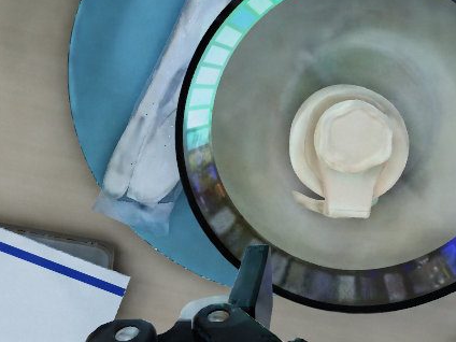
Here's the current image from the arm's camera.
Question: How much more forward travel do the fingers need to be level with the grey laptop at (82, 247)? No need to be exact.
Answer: 15cm

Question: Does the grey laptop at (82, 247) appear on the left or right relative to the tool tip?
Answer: left

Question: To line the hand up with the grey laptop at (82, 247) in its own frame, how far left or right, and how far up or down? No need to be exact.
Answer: 18cm to the left and 7cm down

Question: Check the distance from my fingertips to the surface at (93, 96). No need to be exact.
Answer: 22cm

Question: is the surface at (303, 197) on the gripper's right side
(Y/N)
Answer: N

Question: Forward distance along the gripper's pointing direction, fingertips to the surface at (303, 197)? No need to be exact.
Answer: 15cm

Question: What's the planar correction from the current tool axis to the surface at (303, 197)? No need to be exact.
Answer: 3cm to the left and 3cm down

